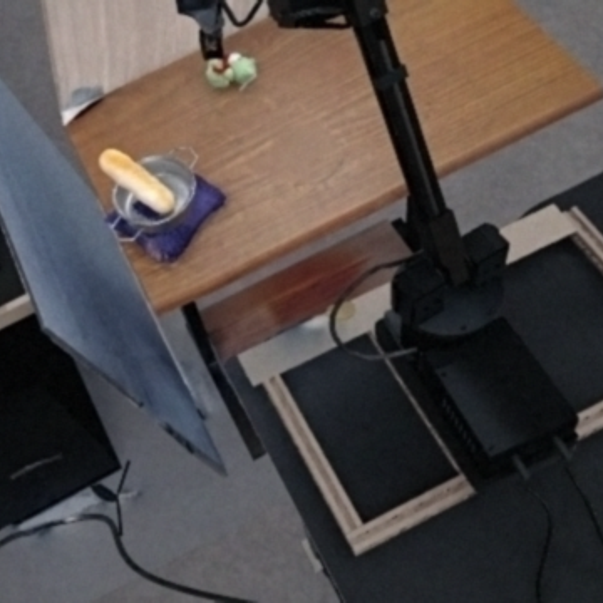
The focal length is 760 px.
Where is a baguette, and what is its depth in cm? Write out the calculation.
Position in the image: (121, 176)
Edge pixels: (101, 154), (172, 207)
Apparent size = √((172 − 101)² + (207 − 154)²) = 89 px
Physical size ≈ 10.3 cm
Depth = focal length × physical size / apparent size = 760 × 10.3 / 89 = 88.0 cm
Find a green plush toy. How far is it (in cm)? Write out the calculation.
Position in the image: (238, 69)
Edge pixels: (207, 66), (256, 76)
Apparent size = √((256 − 207)² + (76 − 66)²) = 50 px
Physical size ≈ 6.5 cm
Depth = focal length × physical size / apparent size = 760 × 6.5 / 50 = 98.8 cm
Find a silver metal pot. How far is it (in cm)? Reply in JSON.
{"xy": [175, 178], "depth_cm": 92.3}
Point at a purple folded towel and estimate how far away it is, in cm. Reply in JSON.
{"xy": [178, 243], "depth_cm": 87.9}
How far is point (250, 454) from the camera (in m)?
1.469
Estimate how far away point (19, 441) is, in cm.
125.5
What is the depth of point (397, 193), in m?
0.889
